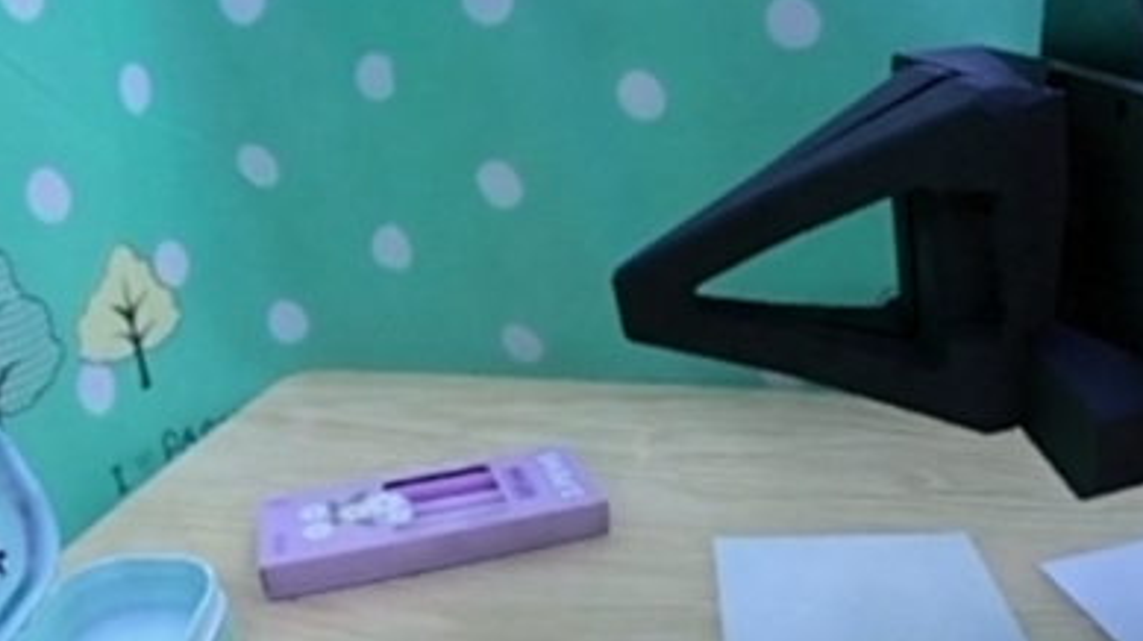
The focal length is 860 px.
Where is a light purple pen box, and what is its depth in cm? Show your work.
Pixel: (556, 501)
Opposite edges: (258, 552), (598, 488)
Apparent span = √((598 − 258)² + (552 − 488)²) = 346 px
Physical span ≈ 14.1 cm
Distance = focal length × physical span ÷ apparent span = 860 × 14.1 ÷ 346 = 35.0 cm
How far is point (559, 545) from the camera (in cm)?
35.1
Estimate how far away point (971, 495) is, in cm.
38.7
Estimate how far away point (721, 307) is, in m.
0.166
